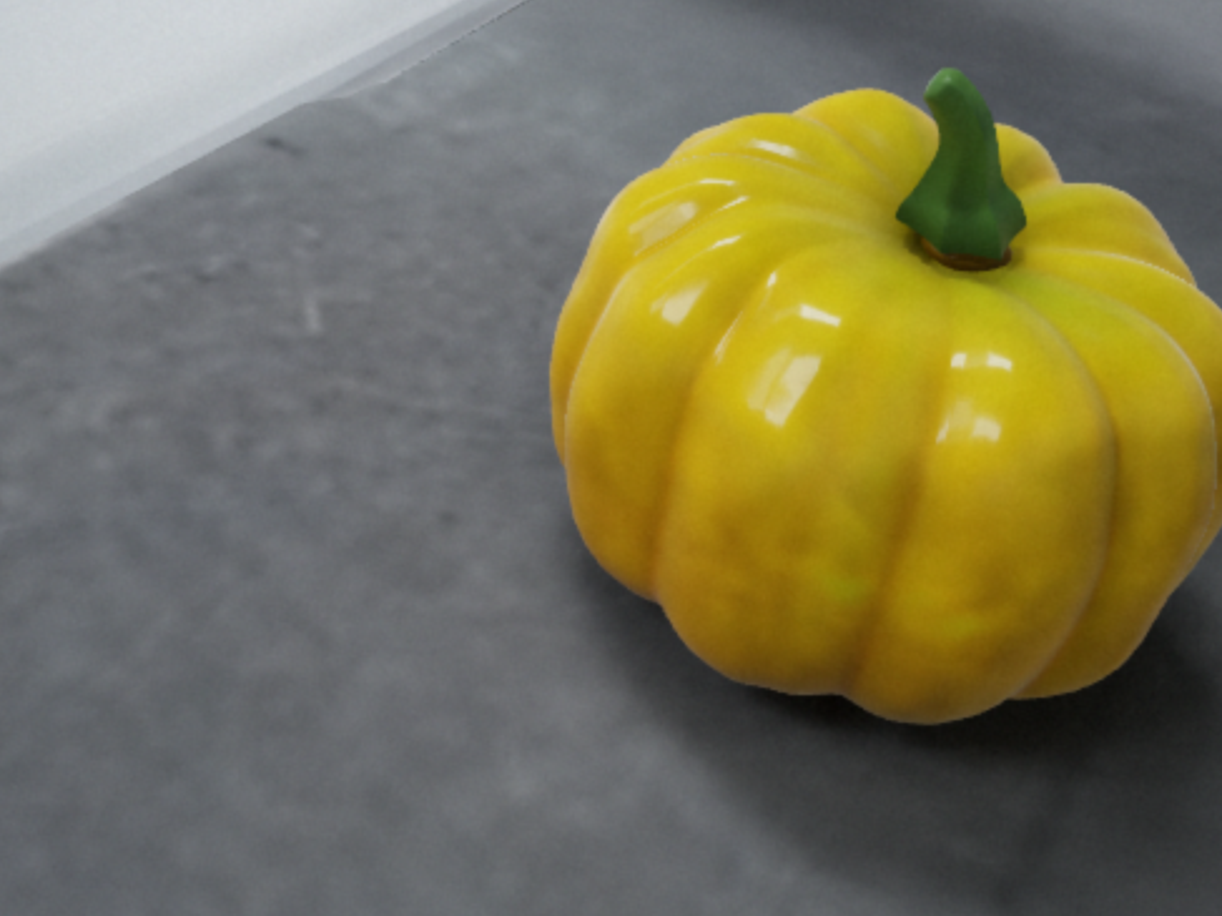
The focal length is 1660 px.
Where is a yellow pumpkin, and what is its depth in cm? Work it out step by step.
Pixel: (957, 365)
Opposite edges: (610, 204), (1162, 607)
Apparent size = sqrt((1162 - 610)^2 + (607 - 204)^2) = 683 px
True size ≈ 7.6 cm
Distance from the camera = focal length * true size / apparent size = 1660 * 7.6 / 683 = 18.5 cm
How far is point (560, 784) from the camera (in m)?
0.189
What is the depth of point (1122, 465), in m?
0.174
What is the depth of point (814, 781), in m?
0.193
